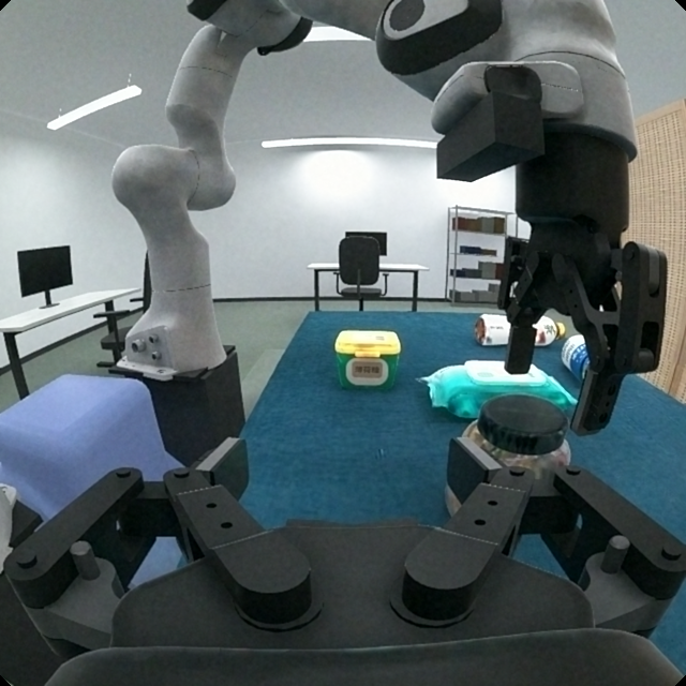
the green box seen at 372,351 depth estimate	44 centimeters
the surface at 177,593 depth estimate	4 centimeters
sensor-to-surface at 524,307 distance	21 centimeters
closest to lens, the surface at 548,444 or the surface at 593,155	The surface at 593,155
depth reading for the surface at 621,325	11 centimeters
